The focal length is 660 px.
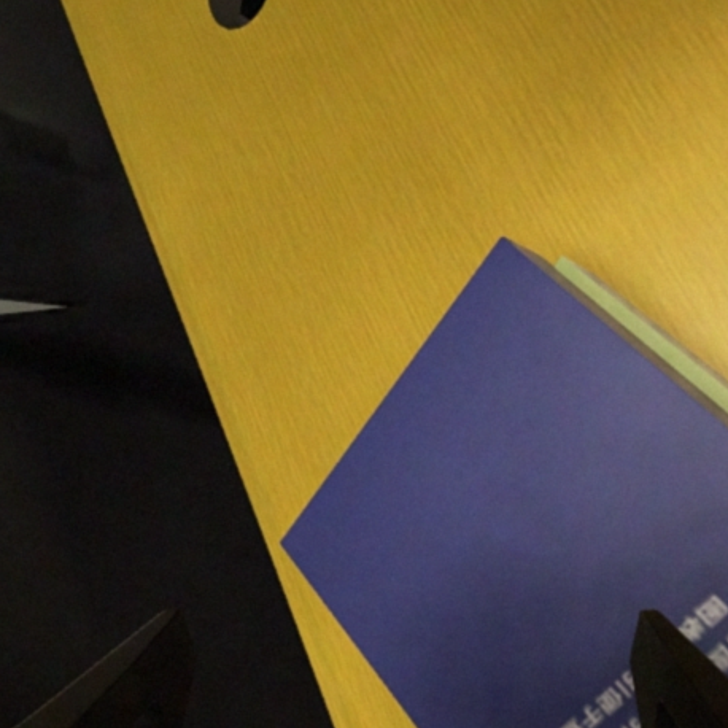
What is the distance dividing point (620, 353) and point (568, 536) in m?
0.060

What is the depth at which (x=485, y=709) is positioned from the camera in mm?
214

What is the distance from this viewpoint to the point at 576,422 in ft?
0.661

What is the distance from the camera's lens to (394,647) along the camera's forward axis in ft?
0.784

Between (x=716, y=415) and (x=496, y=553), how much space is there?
0.277 ft

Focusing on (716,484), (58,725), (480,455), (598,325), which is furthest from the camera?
(480,455)

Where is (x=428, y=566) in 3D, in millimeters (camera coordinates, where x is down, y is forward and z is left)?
(74, 232, -24)

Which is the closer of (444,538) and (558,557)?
(558,557)

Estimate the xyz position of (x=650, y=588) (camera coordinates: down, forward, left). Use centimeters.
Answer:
(6.8, 18.3, -8.7)

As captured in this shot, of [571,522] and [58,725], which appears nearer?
[58,725]

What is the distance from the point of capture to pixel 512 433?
21.5 centimetres

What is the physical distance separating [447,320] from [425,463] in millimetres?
52

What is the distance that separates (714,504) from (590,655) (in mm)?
63

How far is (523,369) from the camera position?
0.214 m

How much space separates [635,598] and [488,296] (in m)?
0.109

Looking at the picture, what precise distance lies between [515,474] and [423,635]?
0.071 m

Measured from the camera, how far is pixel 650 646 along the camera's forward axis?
10.0cm

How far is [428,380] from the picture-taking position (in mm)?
236

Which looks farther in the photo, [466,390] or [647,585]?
[466,390]

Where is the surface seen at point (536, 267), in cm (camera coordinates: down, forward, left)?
(-3.1, 21.3, -5.7)

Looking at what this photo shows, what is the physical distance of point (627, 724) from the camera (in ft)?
0.606

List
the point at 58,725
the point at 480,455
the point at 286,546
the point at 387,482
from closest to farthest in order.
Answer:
the point at 58,725
the point at 480,455
the point at 387,482
the point at 286,546

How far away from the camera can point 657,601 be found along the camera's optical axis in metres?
0.182
